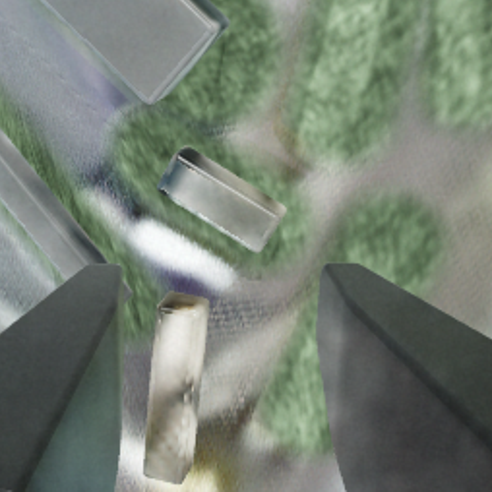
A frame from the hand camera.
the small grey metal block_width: 1.1 cm
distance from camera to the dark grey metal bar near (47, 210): 18.9 cm
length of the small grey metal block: 2.3 cm
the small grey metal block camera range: 17.8 cm
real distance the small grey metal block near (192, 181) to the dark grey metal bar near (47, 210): 3.1 cm
